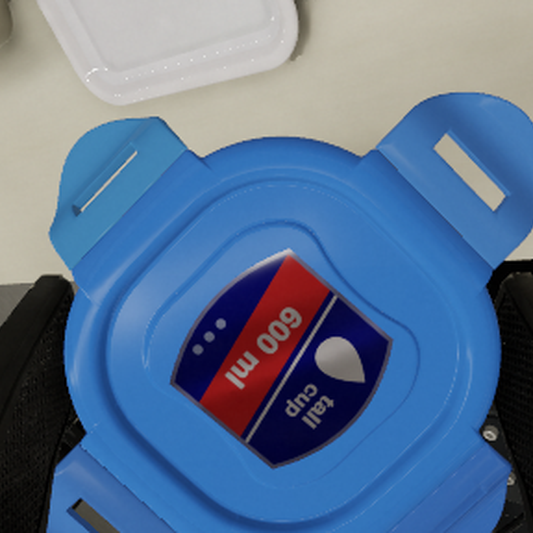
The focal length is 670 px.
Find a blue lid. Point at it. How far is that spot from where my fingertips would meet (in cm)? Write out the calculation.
Where the fingertips would meet: pixel (283, 305), depth ≈ 14.3 cm
Blue lid: pixel (195, 335), depth ≈ 13.4 cm
Forward = object depth − fingertip depth = 13.4 − 14.3 = -0.9 cm
Right of the fingertips ≈ -1.8 cm
Down from the fingertips ≈ 0.5 cm
Distance = √(forward² + right² + down²) = √((-0.9)² + (-1.8)² + 0.5²) = 2.1 cm
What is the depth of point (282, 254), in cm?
13.1
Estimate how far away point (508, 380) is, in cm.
13.4
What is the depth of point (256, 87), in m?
0.406
